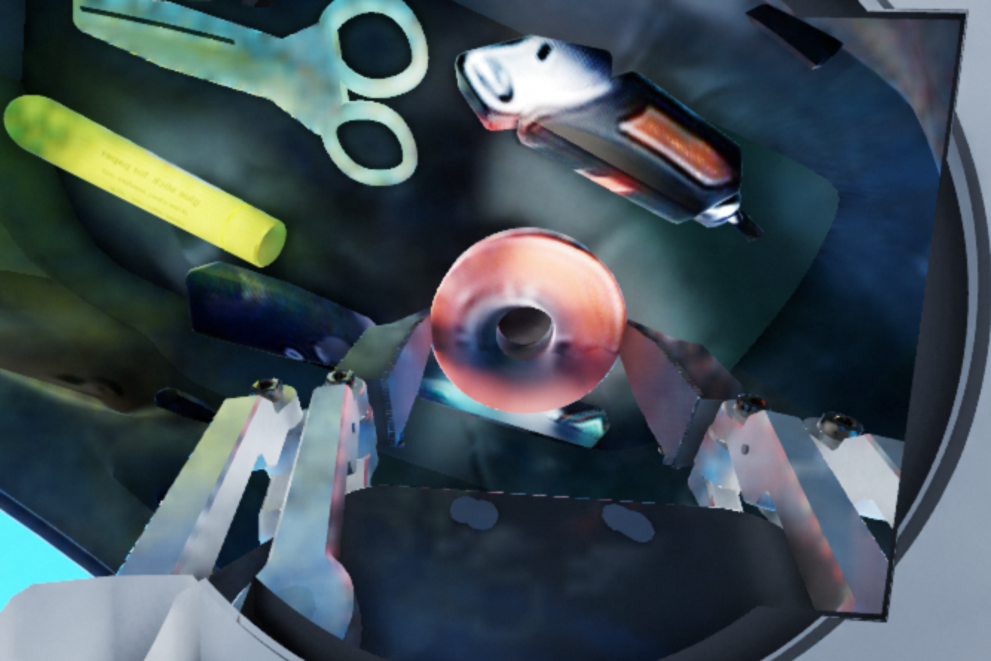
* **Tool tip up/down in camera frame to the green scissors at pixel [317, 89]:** up
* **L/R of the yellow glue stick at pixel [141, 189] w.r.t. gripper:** left
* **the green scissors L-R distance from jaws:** 3 inches left
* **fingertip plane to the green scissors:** 2 inches
